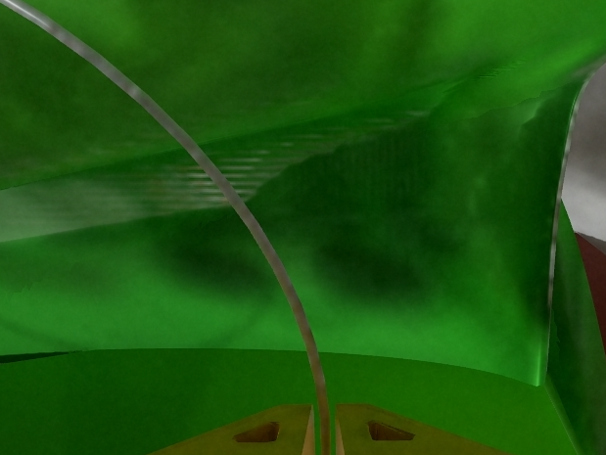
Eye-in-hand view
Now find how far the thin curved wire at x=21, y=10 is from pixel x=504, y=190. (Unit: mm) Answer: My estimate is 154 millimeters.
Now find how far pixel x=411, y=311 is from pixel x=60, y=359. (Unit: mm) Answer: My estimate is 141 millimeters.
Now find how far pixel x=360, y=68 is from pixel x=141, y=374. (Unit: mm) Answer: My estimate is 156 millimeters.
Now find how far pixel x=262, y=150 is from pixel x=371, y=386. (Unit: mm) Answer: My estimate is 85 millimeters.
I want to know how far the thin curved wire at x=21, y=10 is from the camera. (Unit: mm) Answer: It's 64 millimeters away.
Is pixel x=411, y=311 further away from the camera than pixel x=60, y=359? Write 1 for yes and 0 for no. Answer: 0
Pixel x=504, y=190 — depth? (Unit: mm) Answer: It's about 189 millimeters away.
Depth reading at pixel x=262, y=150? (Unit: mm) Answer: That's 190 millimeters.
